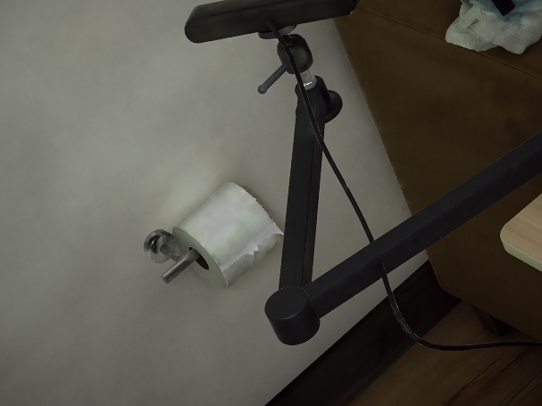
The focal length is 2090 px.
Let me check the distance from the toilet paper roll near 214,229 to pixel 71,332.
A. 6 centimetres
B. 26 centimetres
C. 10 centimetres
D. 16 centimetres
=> B
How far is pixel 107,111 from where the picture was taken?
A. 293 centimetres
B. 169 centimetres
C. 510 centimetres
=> A
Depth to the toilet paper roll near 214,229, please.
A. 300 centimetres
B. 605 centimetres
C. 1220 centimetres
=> A
